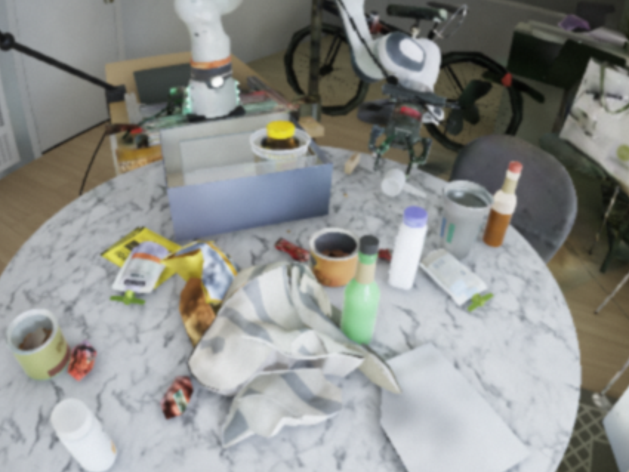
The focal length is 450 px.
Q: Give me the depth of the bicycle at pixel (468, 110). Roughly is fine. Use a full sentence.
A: The distance from the camera to the bicycle at pixel (468, 110) is 104 inches.
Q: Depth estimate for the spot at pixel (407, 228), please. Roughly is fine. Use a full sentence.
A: The spot at pixel (407, 228) has a depth from the camera of 26 inches.
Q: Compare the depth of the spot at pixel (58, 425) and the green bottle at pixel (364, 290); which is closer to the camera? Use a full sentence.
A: Checking the spot at pixel (58, 425) against the green bottle at pixel (364, 290), the one with less depth is the spot at pixel (58, 425).
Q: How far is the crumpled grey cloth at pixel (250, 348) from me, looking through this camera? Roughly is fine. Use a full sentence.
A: From the viewpoint of this photo, the crumpled grey cloth at pixel (250, 348) is 22 inches away.
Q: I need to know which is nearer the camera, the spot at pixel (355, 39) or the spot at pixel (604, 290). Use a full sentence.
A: From the camera's viewpoint, the closer of the spot at pixel (355, 39) and the spot at pixel (604, 290) is the spot at pixel (355, 39).
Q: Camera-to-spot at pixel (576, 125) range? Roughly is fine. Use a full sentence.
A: Measured from the camera, the spot at pixel (576, 125) is 72 inches away.
